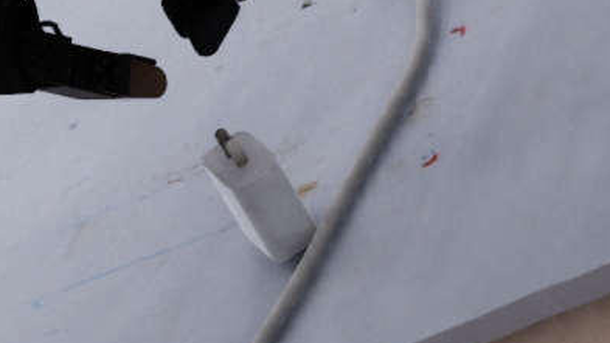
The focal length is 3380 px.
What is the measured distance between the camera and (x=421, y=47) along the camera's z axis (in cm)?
169.1

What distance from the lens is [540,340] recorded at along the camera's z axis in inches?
58.97

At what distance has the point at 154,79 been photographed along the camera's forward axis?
1623 mm

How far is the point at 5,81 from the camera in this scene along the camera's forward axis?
1564mm

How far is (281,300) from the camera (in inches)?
62.92

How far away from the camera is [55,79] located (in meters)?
1.564

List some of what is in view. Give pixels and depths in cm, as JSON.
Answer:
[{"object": "white usb wall charger", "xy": [255, 176], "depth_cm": 160.3}]

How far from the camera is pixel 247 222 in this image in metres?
1.622
